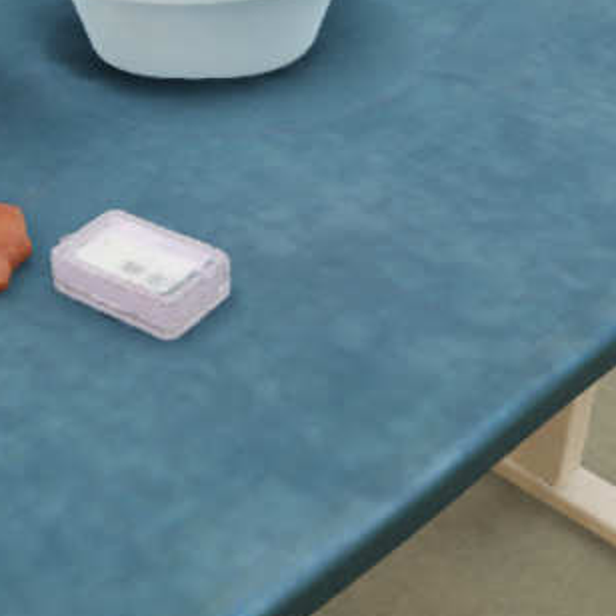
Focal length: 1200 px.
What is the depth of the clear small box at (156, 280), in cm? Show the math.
Physical span ≈ 9.8 cm
Edge pixels: (60, 242), (217, 305)
Apparent span = √((217 − 60)² + (305 − 242)²) = 169 px
Depth = focal length × physical span / apparent span = 1200 × 9.8 / 169 = 69.6 cm
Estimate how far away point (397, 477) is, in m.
0.556
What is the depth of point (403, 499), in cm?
54.5
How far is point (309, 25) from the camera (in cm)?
88.7
